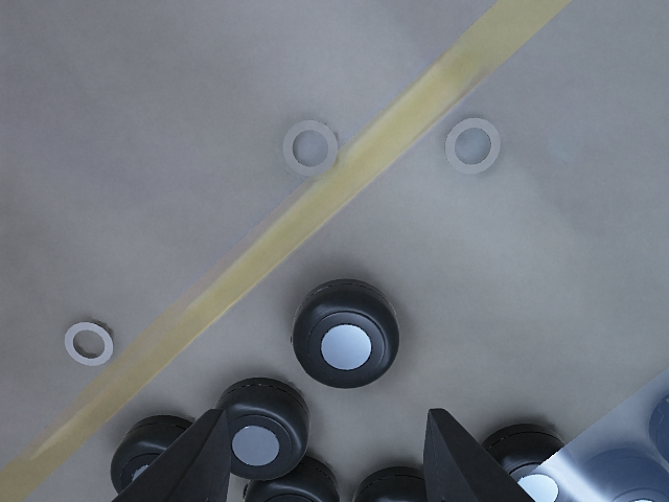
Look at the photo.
the light grey ring at pixel (322, 168) / the surface at (184, 189) distance = 3.7 centimetres
camera proximity the surface at (486, 320) vs the surface at (223, 41) = the surface at (223, 41)
lens-to-light grey ring at pixel (322, 168) distance = 12.5 centimetres
the surface at (184, 189) distance from viewpoint = 12.9 centimetres
